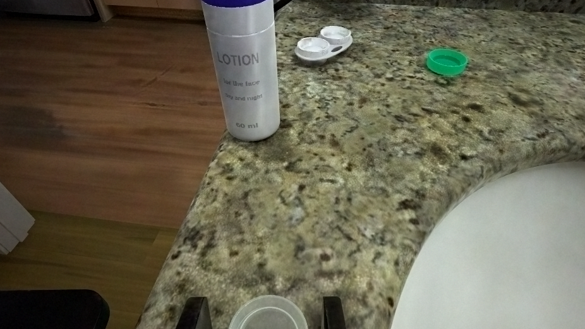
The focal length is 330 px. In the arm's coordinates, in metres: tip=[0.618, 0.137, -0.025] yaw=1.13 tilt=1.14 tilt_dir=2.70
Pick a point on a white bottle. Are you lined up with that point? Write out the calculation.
White bottle: pixel (247, 71)
Spot straight below the gripper: (266, 316)
Error right in the image: about -0.013 m
Error up in the image: about 0.112 m
Image right, in the arm's axes = (cos(yaw), sin(yaw)) = (cos(1.13), sin(1.13)) = (0.427, 0.904)
Image up, in the arm's axes = (-sin(yaw), cos(yaw)) = (-0.904, 0.427)
Move = error right * image right + error up * image up = -0.013 * (0.427, 0.904) + 0.112 * (-0.904, 0.427) = (-0.107, 0.036) m
Target = tip + move = (0.618, 0.137) + (-0.107, 0.036) = (0.511, 0.173) m
Length of the move = sqrt((-0.107)^2 + 0.036^2) = 0.113 m
Lined up (within 0.02 m)? 0.113 >= 0.02, so no
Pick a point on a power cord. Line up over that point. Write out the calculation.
Power cord: pixel (285, 0)
Spot straight below the gripper: (266, 316)
Error right in the image: about 0.004 m
Error up in the image: about 0.314 m
Image right, in the arm's axes = (cos(yaw), sin(yaw)) = (cos(1.13), sin(1.13)) = (0.427, 0.904)
Image up, in the arm's axes = (-sin(yaw), cos(yaw)) = (-0.904, 0.427)
Move = error right * image right + error up * image up = 0.004 * (0.427, 0.904) + 0.314 * (-0.904, 0.427) = (-0.282, 0.138) m
Target = tip + move = (0.618, 0.137) + (-0.282, 0.138) = (0.336, 0.275) m
Length of the move = sqrt((-0.282)^2 + 0.138^2) = 0.314 m
Lined up before moving (within 0.02 m)? 0.314 >= 0.02, so no
